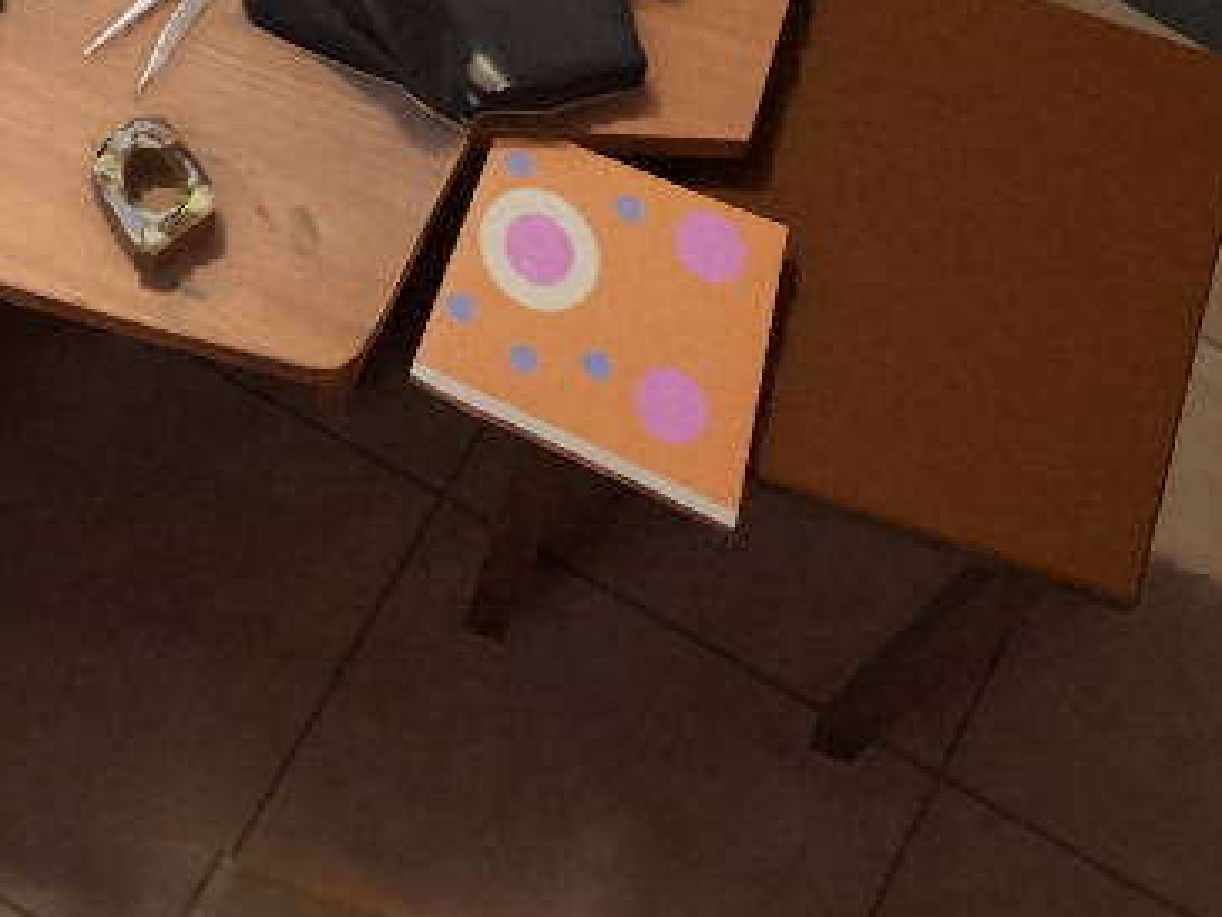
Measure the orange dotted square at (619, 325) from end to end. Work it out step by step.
True size ≈ 16.0 cm
Edges: (450, 260), (762, 381)
Apparent size = √((762 − 450)² + (381 − 260)²) = 335 px
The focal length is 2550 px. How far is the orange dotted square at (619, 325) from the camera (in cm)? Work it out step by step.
Distance from the camera = focal length × true size / apparent size = 2550 × 16.0 / 335 = 121.8 cm
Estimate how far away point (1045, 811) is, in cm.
179.7
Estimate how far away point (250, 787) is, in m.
1.78
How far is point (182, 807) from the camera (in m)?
1.78
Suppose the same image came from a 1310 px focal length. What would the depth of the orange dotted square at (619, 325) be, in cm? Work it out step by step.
Distance from the camera = focal length × true size / apparent size = 1310 × 16.0 / 335 = 62.6 cm
